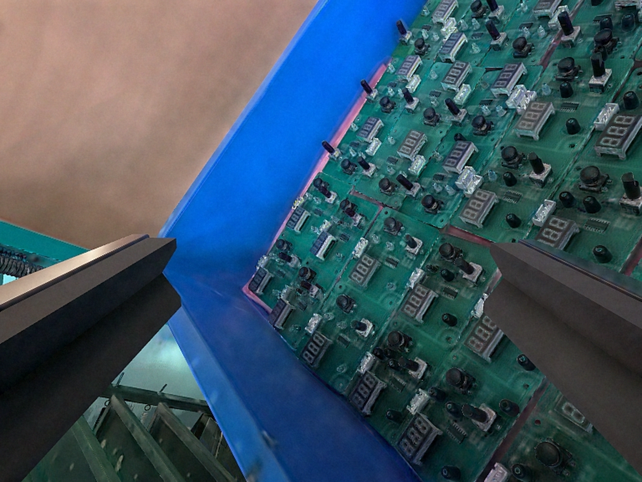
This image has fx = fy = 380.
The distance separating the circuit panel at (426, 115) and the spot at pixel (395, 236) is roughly 4 inches.
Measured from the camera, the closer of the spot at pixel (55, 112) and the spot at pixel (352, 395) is the spot at pixel (352, 395).
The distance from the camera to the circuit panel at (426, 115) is 13 inches.
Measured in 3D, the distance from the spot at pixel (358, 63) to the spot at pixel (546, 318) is 14 inches.
